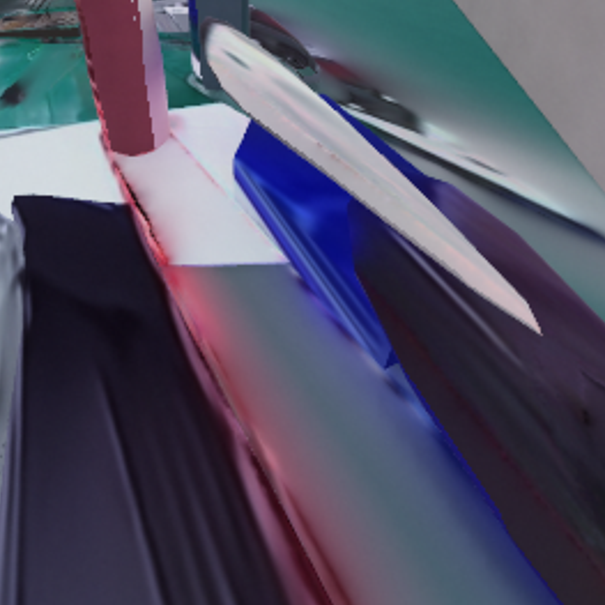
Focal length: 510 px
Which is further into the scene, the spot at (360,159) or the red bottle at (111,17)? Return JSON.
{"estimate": "red bottle at (111,17)"}

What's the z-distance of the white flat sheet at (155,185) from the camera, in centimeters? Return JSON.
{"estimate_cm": 44.7}

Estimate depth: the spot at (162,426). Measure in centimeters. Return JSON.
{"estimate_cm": 29.4}

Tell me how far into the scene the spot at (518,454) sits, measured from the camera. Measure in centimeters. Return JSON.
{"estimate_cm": 28.1}

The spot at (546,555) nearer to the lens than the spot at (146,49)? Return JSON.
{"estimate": true}

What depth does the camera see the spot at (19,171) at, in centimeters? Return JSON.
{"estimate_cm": 44.8}

